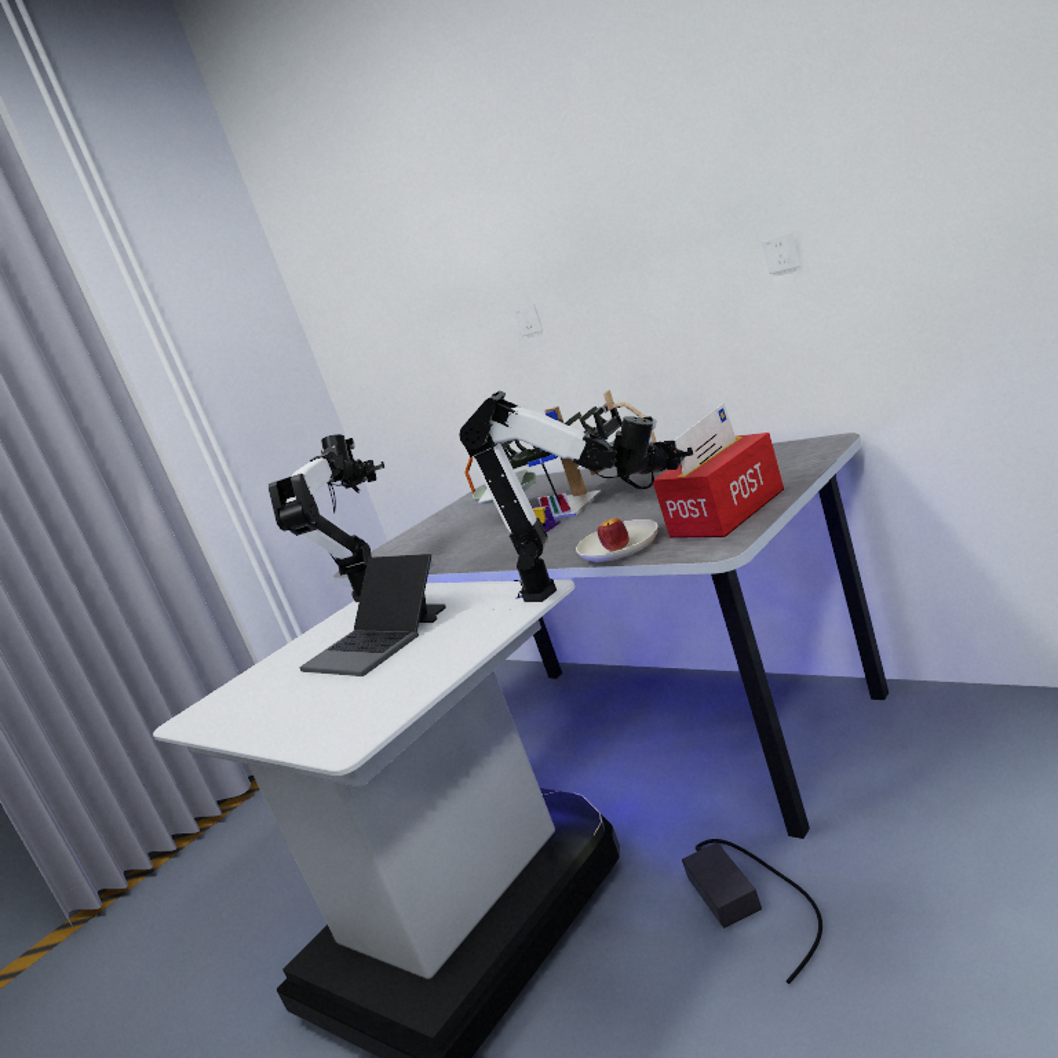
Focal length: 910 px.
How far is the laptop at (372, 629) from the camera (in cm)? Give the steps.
Physical size ≈ 32.5 cm
Edge pixels: (344, 674), (420, 554)
Apparent size = √((420 − 344)² + (674 − 554)²) = 142 px
Distance from the camera = focal length × physical size ÷ apparent size = 910 × 32.5 ÷ 142 = 208.3 cm
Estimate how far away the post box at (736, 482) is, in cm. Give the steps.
Physical size ≈ 29.9 cm
Edge pixels: (664, 519), (776, 463)
Apparent size = √((776 − 664)² + (519 − 463)²) = 125 px
Distance from the camera = focal length × physical size ÷ apparent size = 910 × 29.9 ÷ 125 = 217.7 cm
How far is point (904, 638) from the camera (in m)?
2.524
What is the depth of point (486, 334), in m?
2.966
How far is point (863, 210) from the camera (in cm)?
212.0
